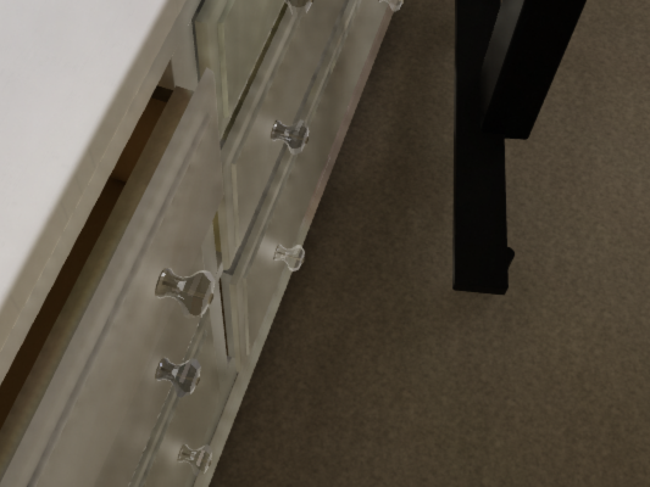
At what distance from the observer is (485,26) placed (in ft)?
4.785

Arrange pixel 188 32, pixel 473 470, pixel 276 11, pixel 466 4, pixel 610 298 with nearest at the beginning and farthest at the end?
1. pixel 188 32
2. pixel 276 11
3. pixel 473 470
4. pixel 610 298
5. pixel 466 4

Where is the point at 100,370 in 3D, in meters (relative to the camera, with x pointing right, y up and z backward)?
(-0.125, -0.071, -0.514)

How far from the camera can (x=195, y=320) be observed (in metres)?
0.844

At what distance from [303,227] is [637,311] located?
0.505 m

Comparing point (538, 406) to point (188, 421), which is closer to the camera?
point (188, 421)

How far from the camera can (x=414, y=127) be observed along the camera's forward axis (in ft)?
4.884

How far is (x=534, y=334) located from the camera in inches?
52.61

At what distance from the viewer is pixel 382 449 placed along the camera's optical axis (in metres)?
1.246

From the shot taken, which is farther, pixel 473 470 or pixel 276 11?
pixel 473 470

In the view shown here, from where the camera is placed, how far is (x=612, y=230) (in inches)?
56.00

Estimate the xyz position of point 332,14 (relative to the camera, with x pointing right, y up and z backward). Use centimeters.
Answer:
(0.8, 24.8, -100.0)

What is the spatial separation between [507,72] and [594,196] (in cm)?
31.5

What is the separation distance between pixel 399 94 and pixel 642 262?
18.22 inches

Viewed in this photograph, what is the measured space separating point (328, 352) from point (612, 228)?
1.591ft

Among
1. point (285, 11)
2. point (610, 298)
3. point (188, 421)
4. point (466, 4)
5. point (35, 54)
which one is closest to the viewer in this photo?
point (35, 54)

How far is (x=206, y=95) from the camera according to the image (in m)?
0.564

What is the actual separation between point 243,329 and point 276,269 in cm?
11.0

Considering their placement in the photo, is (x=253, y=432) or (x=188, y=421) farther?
(x=253, y=432)

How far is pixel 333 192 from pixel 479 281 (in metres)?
0.290

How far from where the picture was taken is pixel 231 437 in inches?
48.87

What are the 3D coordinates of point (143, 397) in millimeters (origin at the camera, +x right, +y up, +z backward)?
(-146, -124, -739)

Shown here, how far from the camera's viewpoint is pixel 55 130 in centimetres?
42.9
